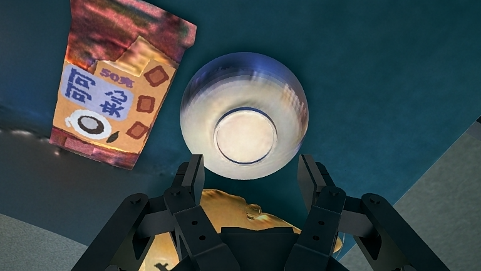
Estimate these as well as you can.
How should I move — left/right, up/down — so the gripper aims at the spot at 11,179 in millimetres? Write numbers in words.
left: two hundred fifty-four millimetres, then down: seventy-one millimetres

left/right distance from the fingertips to the biscuit snack packet @ 102,54
Answer in millimetres. Write numbers in words.
left: one hundred nineteen millimetres

Sideways adjustment for the spot at 168,4 in millimetres? Write numbers in words.
left: sixty-six millimetres

Work out how far the gripper fingertips are from the spot at 429,33. Answer in millimetres. Write numbers in words.
one hundred ninety-six millimetres

vertical distance from gripper axis to the biscuit snack packet @ 102,54 (gripper frame) in millimetres? Write numbers in words.
up: sixty-one millimetres

